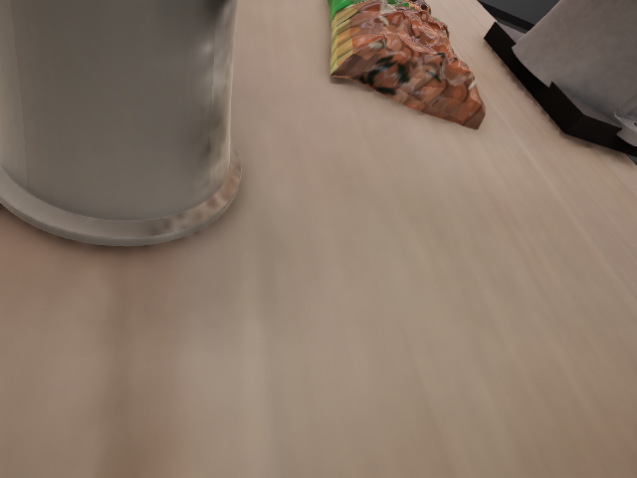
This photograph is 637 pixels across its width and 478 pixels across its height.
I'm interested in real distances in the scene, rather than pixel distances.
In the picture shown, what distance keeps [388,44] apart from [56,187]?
0.651ft

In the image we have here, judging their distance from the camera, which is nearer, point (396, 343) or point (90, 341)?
point (90, 341)

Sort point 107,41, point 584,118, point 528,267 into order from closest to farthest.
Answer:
point 107,41 → point 528,267 → point 584,118

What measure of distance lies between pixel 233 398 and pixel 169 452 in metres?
0.017

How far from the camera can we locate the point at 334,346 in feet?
0.359

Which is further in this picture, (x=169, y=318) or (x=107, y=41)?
(x=169, y=318)

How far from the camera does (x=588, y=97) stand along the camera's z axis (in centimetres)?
31.0

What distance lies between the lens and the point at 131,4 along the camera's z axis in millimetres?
69

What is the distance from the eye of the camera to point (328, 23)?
0.271 meters

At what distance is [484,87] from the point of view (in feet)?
1.013

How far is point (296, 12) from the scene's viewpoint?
0.261m

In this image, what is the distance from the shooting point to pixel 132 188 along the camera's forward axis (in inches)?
3.79

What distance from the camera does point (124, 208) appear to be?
100mm

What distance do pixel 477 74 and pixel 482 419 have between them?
0.304 metres

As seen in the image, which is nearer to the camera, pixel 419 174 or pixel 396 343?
pixel 396 343

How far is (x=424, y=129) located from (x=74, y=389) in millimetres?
205

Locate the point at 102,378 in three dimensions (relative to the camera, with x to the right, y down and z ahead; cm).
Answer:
(-4.9, 3.1, 8.3)

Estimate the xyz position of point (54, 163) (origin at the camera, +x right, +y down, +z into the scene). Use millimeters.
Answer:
(-64, -18, 89)

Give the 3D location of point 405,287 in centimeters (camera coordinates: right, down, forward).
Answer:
(3.2, 1.8, 13.4)

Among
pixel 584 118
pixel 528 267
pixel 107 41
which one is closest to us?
pixel 107 41

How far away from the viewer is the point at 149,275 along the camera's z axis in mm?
102

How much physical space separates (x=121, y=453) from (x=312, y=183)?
0.107m

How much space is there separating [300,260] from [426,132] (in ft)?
0.444
